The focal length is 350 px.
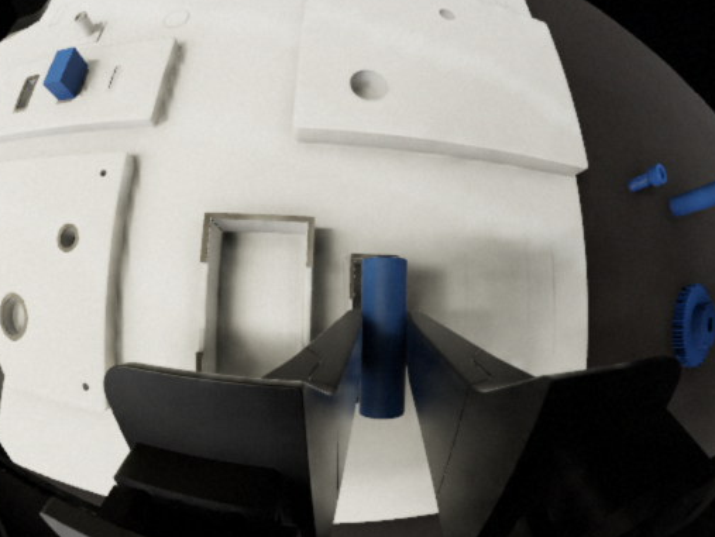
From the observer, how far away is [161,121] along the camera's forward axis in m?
0.133

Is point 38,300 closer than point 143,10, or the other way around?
point 38,300

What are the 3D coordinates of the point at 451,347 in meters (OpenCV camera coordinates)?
(0.022, 0.018, 0.078)

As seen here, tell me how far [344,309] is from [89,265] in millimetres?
107

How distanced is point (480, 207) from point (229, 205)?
0.360 feet

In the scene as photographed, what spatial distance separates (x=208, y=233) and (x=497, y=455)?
0.106 m

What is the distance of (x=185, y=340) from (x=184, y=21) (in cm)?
16.4

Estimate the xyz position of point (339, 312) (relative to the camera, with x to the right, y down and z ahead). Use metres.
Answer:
(-0.007, 0.017, 0.137)

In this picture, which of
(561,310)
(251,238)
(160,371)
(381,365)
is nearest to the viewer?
(160,371)

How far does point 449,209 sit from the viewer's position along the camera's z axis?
0.150m

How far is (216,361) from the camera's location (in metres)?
0.126

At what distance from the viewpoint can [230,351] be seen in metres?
0.128

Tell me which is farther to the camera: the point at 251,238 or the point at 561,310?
the point at 561,310

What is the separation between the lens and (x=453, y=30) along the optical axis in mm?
149

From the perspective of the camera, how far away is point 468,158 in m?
0.154

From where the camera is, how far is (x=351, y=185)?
14.4 centimetres

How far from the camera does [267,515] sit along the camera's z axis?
3.5cm
